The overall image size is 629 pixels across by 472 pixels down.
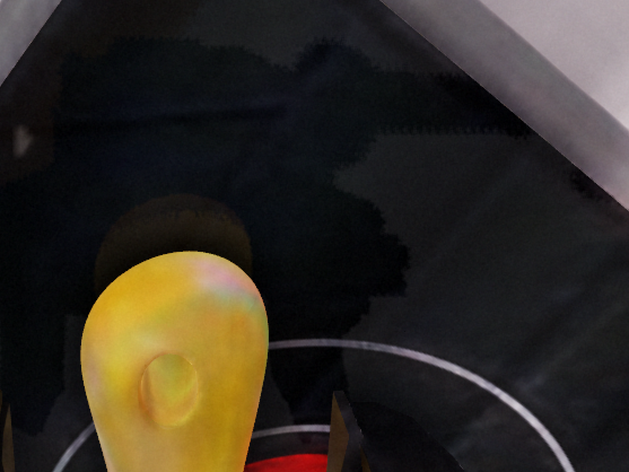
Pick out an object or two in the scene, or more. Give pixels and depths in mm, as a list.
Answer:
- utensil (139, 366): 101 mm

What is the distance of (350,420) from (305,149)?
0.115ft

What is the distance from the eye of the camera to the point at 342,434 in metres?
0.113

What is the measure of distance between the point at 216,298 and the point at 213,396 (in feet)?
0.039

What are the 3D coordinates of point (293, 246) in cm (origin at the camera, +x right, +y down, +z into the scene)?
(-0.3, 0.1, 12.1)

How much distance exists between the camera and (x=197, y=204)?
11.6 centimetres

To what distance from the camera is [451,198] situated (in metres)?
0.121

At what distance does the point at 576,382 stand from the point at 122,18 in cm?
8.5

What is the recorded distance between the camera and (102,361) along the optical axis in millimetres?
103

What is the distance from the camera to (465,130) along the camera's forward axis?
117 mm

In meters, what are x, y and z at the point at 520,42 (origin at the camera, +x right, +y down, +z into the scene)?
(0.026, -0.025, 0.114)

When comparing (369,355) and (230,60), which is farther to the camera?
(369,355)

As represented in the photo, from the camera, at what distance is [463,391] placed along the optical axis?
0.135m

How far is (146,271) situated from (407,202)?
0.122 feet

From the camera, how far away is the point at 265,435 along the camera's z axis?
0.437ft

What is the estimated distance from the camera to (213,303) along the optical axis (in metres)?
0.103
